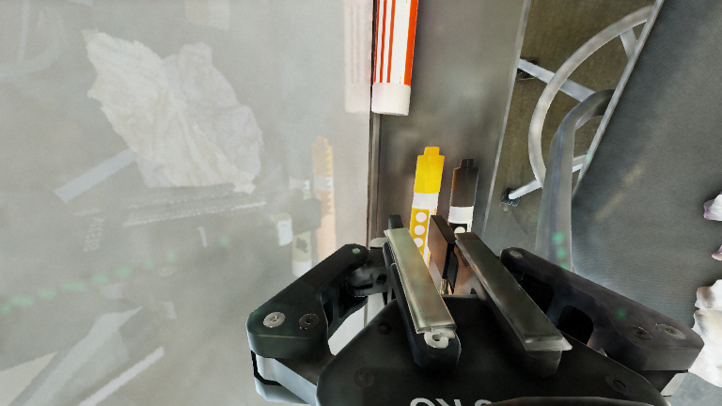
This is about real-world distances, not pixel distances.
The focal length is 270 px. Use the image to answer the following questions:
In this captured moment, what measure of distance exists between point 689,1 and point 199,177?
0.347 metres

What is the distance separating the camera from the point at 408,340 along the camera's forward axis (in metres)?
0.075

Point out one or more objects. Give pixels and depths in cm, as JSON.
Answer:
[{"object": "red marker", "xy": [387, 63], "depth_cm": 16.0}]

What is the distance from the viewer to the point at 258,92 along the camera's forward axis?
93mm

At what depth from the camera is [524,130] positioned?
90.2 centimetres

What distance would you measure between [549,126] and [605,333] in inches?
39.04

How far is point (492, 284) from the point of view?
8.5cm

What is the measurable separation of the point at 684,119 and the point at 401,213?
243 mm

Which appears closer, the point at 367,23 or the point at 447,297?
the point at 447,297

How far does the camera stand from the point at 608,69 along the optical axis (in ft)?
2.525

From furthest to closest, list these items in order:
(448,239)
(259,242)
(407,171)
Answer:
(407,171)
(448,239)
(259,242)

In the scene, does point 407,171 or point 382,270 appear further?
point 407,171

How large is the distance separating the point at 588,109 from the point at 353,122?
27.1 cm

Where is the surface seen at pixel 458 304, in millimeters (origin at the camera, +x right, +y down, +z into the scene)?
(33, 34, 91)

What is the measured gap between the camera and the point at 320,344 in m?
0.077

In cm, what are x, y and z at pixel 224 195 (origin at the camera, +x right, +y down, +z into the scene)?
(-4.5, -0.3, 8.8)

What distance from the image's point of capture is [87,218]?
5.8 cm

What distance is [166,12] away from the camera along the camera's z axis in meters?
0.065
